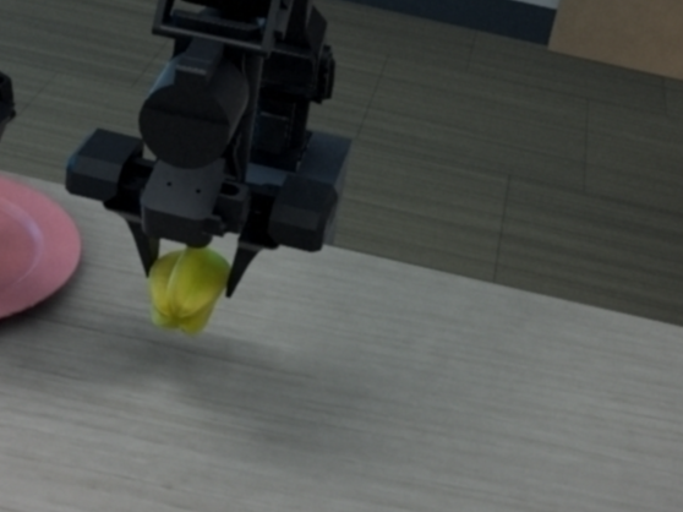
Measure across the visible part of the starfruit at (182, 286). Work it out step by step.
Physical size ≈ 5.4 cm
Edge pixels: (149, 277), (218, 296)
Size in the image = sqrt((218 - 149)^2 + (296 - 277)^2) = 72 px
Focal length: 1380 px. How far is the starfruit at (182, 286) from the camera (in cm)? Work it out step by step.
Depth = focal length * physical size / size in the image = 1380 * 5.4 / 72 = 103.5 cm
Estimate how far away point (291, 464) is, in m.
0.991
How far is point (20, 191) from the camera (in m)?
1.215
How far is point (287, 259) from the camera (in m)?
1.227
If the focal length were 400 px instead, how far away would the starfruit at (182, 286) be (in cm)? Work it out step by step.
Depth = focal length * physical size / size in the image = 400 * 5.4 / 72 = 30.0 cm
